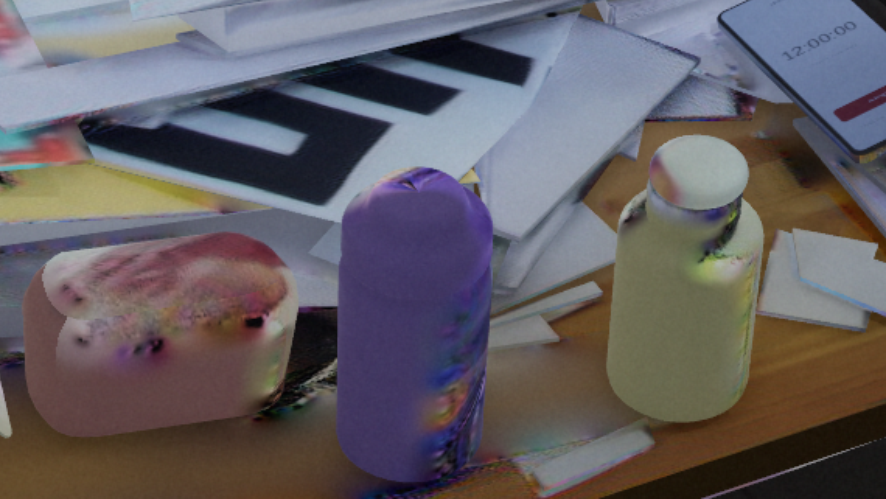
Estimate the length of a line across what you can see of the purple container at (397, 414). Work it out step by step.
Actual size ≈ 7.6 cm
Edge pixels: (337, 323), (489, 325)
Size in pixels = √((489 - 337)² + (325 - 323)²) = 152 px
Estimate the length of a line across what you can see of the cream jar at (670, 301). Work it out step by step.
Actual size ≈ 7.5 cm
Edge pixels: (612, 295), (755, 311)
Size in pixels = √((755 - 612)² + (311 - 295)²) = 144 px
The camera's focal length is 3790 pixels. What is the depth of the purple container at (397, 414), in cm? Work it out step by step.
Depth = focal length · actual size / size in pixels = 3790 · 7.6 / 152 = 189.5 cm
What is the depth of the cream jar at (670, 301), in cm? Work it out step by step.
Depth = focal length · actual size / size in pixels = 3790 · 7.5 / 144 = 197.4 cm
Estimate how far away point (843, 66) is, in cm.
220.9
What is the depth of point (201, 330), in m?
1.929
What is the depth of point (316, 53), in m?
2.128
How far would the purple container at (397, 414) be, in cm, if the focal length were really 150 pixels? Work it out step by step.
Depth = focal length · actual size / size in pixels = 150 · 7.6 / 152 = 7.5 cm
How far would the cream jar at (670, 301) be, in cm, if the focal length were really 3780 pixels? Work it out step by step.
Depth = focal length · actual size / size in pixels = 3780 · 7.5 / 144 = 196.9 cm
